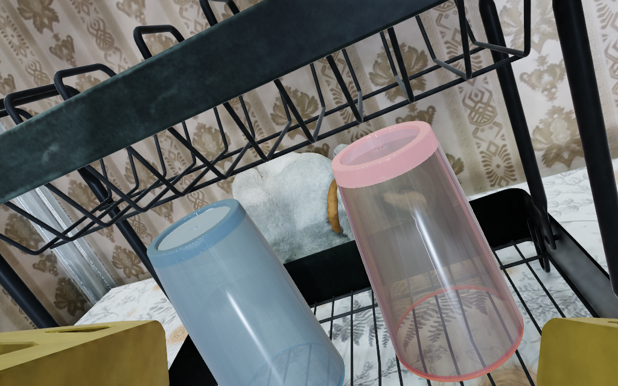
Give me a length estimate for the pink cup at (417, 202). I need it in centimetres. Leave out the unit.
15.5

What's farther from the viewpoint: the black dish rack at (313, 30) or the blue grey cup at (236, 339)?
blue grey cup

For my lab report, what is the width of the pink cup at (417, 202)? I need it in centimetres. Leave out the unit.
7.1

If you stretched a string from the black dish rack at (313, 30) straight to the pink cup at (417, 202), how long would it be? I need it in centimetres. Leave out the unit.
13.8

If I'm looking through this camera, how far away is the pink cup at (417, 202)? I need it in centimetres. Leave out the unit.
22.1

